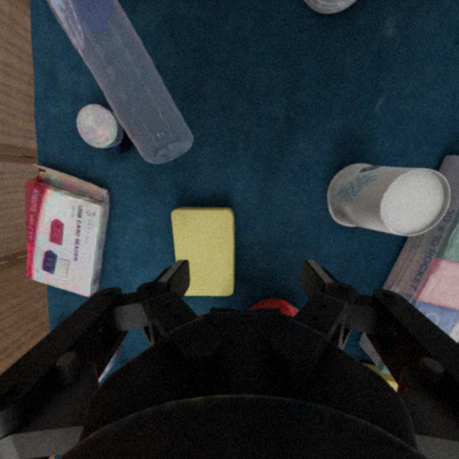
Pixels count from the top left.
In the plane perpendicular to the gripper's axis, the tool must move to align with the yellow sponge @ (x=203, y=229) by 4.8 cm to the left and 1.5 cm up.
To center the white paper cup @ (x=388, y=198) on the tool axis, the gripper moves 11.5 cm to the right and 5.3 cm up.
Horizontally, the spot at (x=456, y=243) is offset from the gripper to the right.
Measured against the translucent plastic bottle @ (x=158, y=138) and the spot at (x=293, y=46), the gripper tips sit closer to the translucent plastic bottle @ (x=158, y=138).
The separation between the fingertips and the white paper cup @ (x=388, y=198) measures 12.8 cm.
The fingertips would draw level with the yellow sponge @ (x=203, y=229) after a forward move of 7.5 cm.
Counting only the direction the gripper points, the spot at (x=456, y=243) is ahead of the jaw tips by 5.8 cm.
